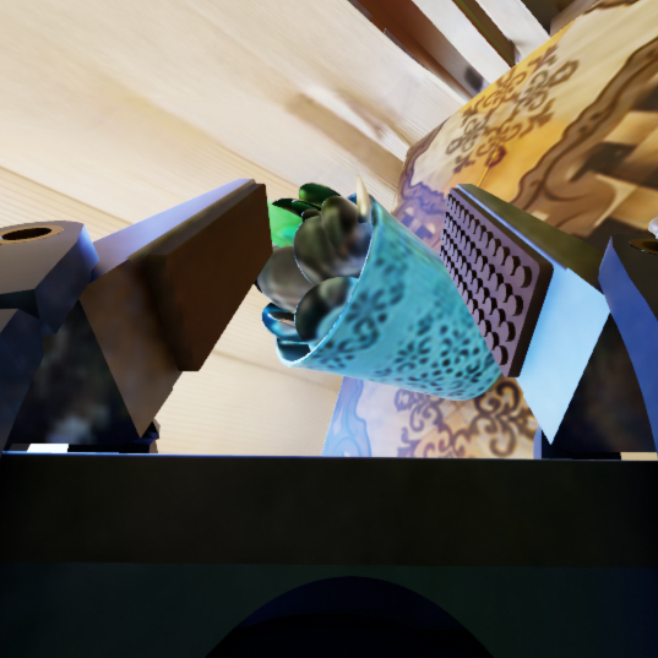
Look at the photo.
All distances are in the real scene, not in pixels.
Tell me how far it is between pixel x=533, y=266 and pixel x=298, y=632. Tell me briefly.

roughly 4.6 cm

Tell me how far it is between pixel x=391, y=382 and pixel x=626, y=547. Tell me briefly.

roughly 20.1 cm

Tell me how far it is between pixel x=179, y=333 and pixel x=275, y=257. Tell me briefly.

roughly 12.6 cm

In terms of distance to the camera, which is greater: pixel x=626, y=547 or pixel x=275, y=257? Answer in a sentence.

Pixel x=275, y=257 is more distant.

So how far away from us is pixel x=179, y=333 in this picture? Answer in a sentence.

It's roughly 5.3 cm from the lens.

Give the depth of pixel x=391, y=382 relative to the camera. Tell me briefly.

Depth: 21.2 cm.

